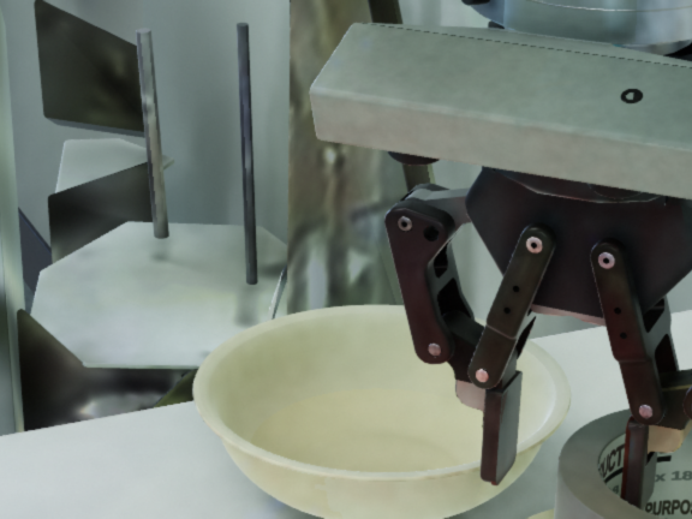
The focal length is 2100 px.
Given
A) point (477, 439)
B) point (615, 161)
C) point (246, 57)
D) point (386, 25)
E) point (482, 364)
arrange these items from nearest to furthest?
point (615, 161) < point (386, 25) < point (482, 364) < point (477, 439) < point (246, 57)

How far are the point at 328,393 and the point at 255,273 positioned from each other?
0.945 m

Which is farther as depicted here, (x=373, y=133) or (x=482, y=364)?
(x=482, y=364)

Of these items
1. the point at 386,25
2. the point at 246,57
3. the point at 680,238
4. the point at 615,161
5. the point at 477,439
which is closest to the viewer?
the point at 615,161

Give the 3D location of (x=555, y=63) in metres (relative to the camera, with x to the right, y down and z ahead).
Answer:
(0.061, -0.057, 0.613)

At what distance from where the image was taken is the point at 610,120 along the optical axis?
59.0cm

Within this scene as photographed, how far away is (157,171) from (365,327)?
1025 millimetres

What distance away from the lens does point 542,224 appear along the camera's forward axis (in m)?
0.704

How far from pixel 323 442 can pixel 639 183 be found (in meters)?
0.338

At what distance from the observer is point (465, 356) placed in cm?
74.2

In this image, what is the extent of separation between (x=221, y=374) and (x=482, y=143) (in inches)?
11.85

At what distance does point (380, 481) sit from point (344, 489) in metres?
0.019

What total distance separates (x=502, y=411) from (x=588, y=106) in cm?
17.7

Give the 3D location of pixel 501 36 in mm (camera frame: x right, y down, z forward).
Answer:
(47, -67, 632)

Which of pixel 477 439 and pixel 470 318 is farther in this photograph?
pixel 477 439

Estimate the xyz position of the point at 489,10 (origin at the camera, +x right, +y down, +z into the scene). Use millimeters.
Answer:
(45, -78, 657)

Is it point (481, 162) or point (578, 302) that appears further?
point (578, 302)

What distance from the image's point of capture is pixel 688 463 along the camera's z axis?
2.543 feet

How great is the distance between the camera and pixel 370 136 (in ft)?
2.037

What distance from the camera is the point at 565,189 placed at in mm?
670

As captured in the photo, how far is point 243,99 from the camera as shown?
1794mm

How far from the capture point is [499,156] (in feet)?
1.990

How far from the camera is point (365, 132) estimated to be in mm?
621
